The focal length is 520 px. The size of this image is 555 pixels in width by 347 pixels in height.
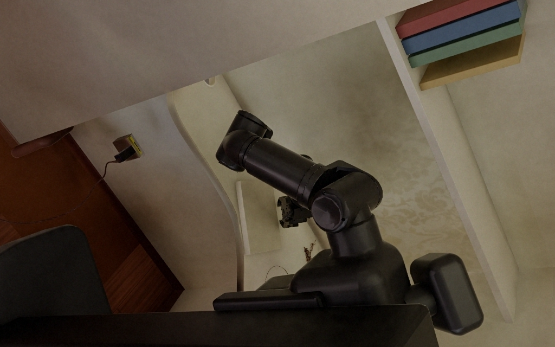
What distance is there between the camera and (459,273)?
965 millimetres

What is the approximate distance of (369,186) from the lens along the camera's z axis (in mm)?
1003

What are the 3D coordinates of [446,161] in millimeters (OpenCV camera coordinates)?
(387, -27, 1196)

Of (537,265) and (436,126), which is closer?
(436,126)

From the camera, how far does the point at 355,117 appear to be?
1.46 m

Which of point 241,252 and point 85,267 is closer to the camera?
point 241,252

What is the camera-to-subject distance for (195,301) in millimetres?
2250

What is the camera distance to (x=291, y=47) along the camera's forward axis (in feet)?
3.80

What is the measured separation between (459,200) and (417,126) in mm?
255

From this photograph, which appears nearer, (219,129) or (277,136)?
(219,129)

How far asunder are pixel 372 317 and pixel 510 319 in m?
0.76

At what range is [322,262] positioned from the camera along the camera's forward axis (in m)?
1.00

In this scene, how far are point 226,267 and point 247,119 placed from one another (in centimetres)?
112.6

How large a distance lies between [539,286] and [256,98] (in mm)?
963

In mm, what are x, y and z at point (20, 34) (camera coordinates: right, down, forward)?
(-755, -409, 1535)

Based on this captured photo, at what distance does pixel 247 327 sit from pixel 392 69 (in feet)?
2.49

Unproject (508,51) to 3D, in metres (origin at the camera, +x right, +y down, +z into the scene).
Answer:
(0.466, -0.245, 1.052)

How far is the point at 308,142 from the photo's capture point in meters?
1.58

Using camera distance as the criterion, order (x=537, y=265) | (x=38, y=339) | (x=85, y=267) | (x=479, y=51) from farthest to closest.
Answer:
(x=85, y=267)
(x=537, y=265)
(x=38, y=339)
(x=479, y=51)

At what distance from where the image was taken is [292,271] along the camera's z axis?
1672mm

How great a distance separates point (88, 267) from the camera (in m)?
1.79

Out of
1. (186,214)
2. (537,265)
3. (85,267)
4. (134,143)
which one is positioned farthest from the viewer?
(186,214)

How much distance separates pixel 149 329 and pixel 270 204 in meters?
0.62
